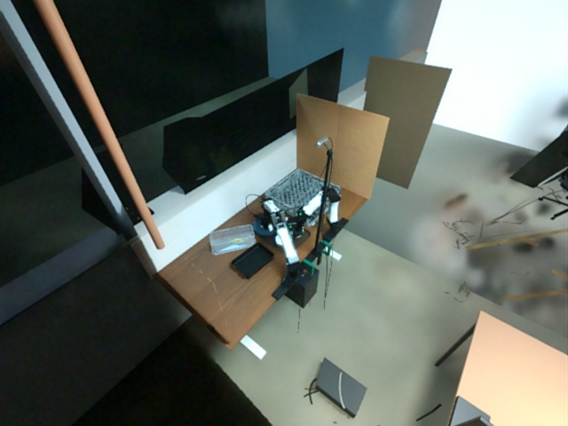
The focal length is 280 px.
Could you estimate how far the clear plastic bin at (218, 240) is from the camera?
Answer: 2.13 metres.
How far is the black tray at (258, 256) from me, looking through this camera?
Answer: 2.03 metres.
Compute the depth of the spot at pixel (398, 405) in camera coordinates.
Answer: 1.99 metres.
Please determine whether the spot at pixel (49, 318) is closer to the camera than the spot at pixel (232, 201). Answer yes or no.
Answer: Yes.
